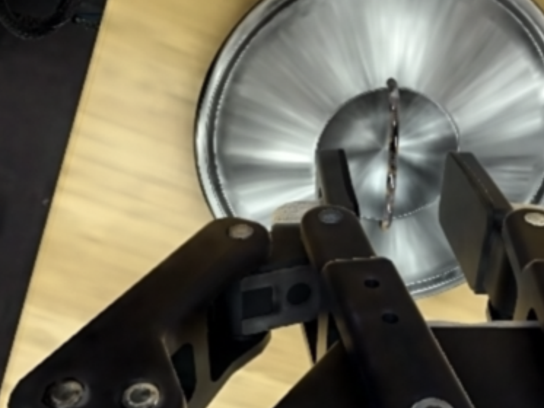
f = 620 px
(1) Does the spot at x=54, y=373 fall at a range of less than 50 mm from the camera?
Options: Yes | No
Solution: No
(2) I'd like the distance from the camera to the spot at x=531, y=18.
Options: 96 mm | 177 mm | 326 mm
Solution: 177 mm
(3) Distance between the spot at x=403, y=91 and the spot at x=94, y=219 please
Options: 53 mm | 113 mm | 241 mm | 514 mm
Solution: 113 mm
(4) Compare the depth of the spot at x=94, y=219 and the spot at x=403, y=91; which is closer to the camera?
Options: the spot at x=403, y=91 | the spot at x=94, y=219
Solution: the spot at x=403, y=91
(5) Any idea how far the spot at x=496, y=70 is from the spot at x=468, y=174?
Options: 205 mm | 102 mm | 50 mm | 413 mm
Solution: 50 mm
(6) Looking at this photo, is the spot at x=496, y=70 or the spot at x=468, y=174 farther from where the picture was taken?
Options: the spot at x=496, y=70 | the spot at x=468, y=174
Solution: the spot at x=496, y=70
(7) Is the spot at x=353, y=171 more than 400 mm from where the picture was taken?
Options: Yes | No
Solution: No
